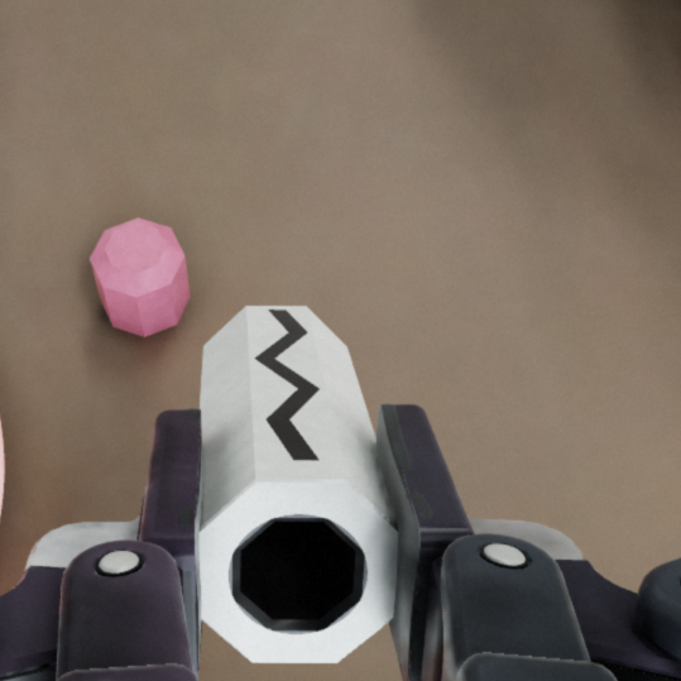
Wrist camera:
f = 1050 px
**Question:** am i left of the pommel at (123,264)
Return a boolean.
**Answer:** false

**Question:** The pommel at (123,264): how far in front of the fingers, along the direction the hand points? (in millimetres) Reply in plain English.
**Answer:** In the gripper's forward direction, the gap from the tips to the pommel at (123,264) measures 182 mm.

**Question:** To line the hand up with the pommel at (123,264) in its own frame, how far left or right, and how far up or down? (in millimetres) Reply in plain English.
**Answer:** To center the pommel at (123,264) on the tool axis, the gripper moves 41 mm left and 22 mm down.

